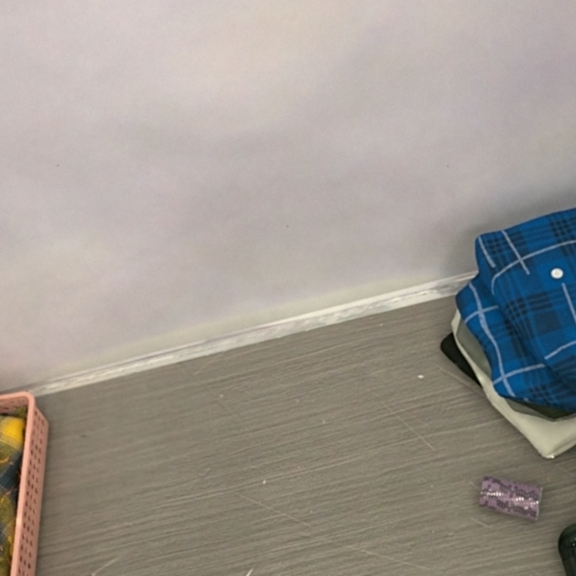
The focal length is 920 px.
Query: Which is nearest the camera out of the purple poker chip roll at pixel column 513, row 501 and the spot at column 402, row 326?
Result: purple poker chip roll at pixel column 513, row 501
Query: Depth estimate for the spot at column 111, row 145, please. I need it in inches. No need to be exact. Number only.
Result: 40
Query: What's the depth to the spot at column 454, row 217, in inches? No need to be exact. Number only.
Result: 48
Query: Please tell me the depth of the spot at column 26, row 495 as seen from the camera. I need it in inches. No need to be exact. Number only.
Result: 47
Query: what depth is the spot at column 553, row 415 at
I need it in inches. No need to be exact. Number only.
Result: 43
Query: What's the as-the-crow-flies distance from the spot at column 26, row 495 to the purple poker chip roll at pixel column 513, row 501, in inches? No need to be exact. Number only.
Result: 24
